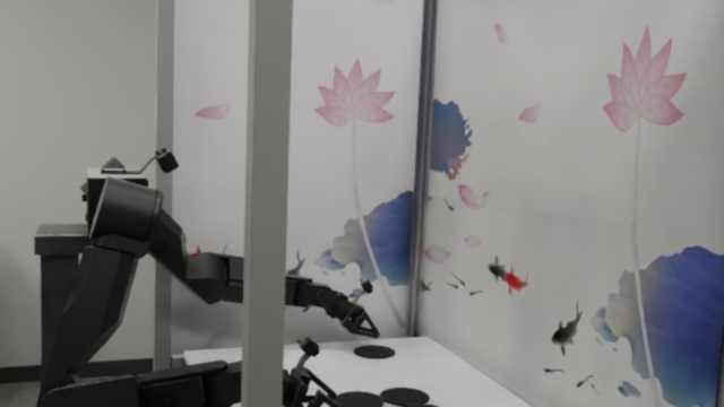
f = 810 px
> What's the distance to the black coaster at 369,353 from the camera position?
2.17 m
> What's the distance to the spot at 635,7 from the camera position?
1.52 m
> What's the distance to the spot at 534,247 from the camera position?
1.86 m
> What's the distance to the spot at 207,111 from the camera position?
2.17 m
